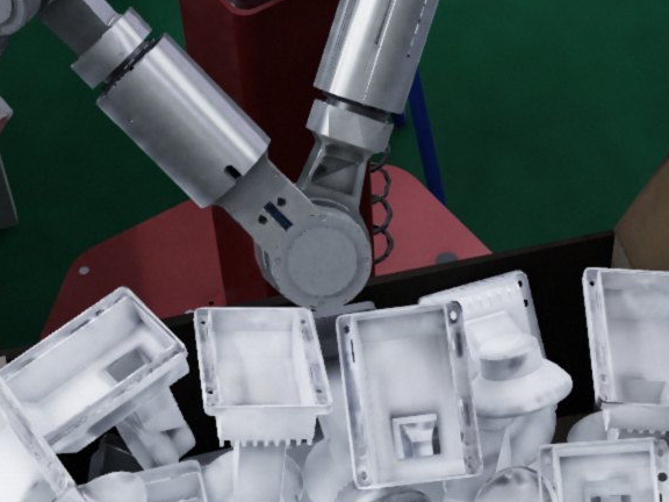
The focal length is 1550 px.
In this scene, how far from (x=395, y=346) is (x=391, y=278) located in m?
0.12

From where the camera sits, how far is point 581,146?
2.49 meters

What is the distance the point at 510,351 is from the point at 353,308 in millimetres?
162

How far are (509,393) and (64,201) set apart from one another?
139.9 cm

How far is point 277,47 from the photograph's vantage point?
1434 millimetres

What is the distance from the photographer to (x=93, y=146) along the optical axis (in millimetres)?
2544

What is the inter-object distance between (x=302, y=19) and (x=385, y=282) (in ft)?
0.91

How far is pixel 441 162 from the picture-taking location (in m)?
2.48

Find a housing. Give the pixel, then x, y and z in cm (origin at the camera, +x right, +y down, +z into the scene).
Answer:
(92, 364), at (-19.9, 9.3, 127.3)

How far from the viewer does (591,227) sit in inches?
93.20

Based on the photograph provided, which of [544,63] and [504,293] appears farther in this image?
[544,63]

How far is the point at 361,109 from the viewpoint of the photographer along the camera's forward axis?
97.3 cm

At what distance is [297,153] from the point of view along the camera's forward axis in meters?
1.54

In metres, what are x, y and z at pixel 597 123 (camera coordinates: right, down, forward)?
(0.426, -0.206, 2.520)

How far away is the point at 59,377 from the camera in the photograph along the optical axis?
1.26 metres

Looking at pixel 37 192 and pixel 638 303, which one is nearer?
pixel 638 303

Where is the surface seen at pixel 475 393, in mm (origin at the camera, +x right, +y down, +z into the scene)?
(110, 111, 1217)
